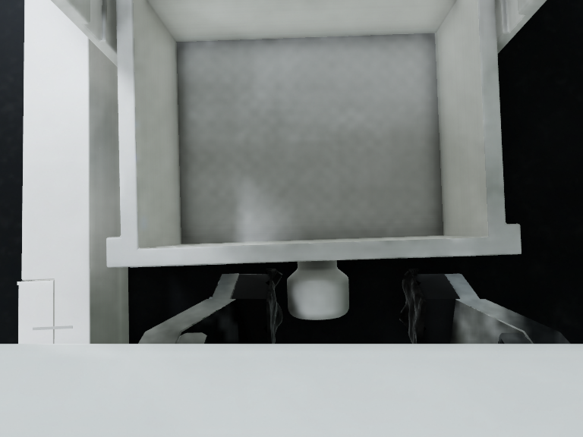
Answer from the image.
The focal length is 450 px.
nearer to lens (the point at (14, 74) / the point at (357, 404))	The point at (357, 404)
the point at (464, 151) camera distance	13.3cm
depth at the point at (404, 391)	6.9cm
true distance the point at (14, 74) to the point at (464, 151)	16.3cm
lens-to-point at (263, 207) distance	16.0cm
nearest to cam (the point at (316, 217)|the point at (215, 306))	The point at (215, 306)
